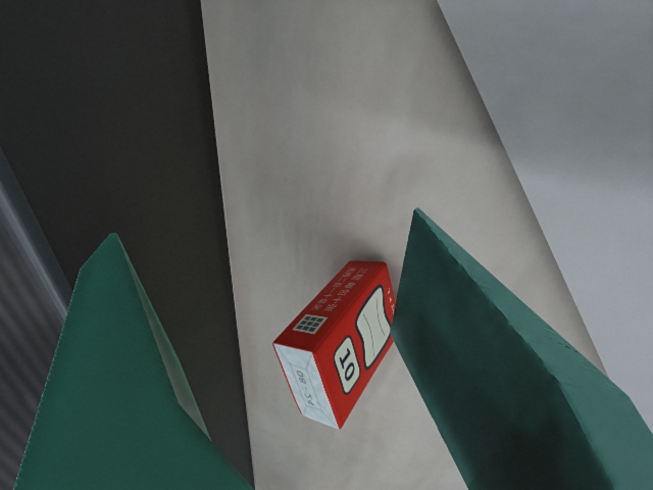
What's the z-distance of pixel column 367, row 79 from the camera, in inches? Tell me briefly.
Pixel column 367, row 79 has a depth from the camera of 6.3 in.

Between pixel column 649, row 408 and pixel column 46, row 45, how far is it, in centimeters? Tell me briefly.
Measured in 3D, the distance from pixel column 46, row 45 to pixel column 649, row 408 is 29.5 cm.

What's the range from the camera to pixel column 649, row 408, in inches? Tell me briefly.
Pixel column 649, row 408 has a depth from the camera of 6.1 in.

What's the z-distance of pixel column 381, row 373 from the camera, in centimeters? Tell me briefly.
The camera is separated from pixel column 381, row 373 by 26.0 cm.

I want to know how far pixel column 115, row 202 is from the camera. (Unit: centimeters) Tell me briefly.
The distance between the lens and pixel column 115, row 202 is 18.8 cm.

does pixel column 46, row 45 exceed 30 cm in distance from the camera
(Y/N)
N

